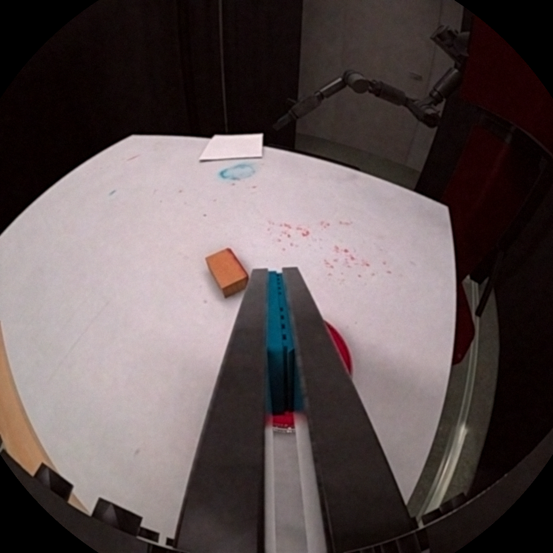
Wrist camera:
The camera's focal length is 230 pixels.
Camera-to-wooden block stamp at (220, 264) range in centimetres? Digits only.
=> 17.3
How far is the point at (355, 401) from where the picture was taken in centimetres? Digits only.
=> 2.5
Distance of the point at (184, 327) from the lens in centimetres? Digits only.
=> 15.6
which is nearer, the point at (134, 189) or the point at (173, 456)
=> point at (173, 456)
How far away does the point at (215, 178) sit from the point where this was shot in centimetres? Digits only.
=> 28.6
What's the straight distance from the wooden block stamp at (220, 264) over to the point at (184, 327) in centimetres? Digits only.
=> 5.7
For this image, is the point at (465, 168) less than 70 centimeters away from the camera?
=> yes
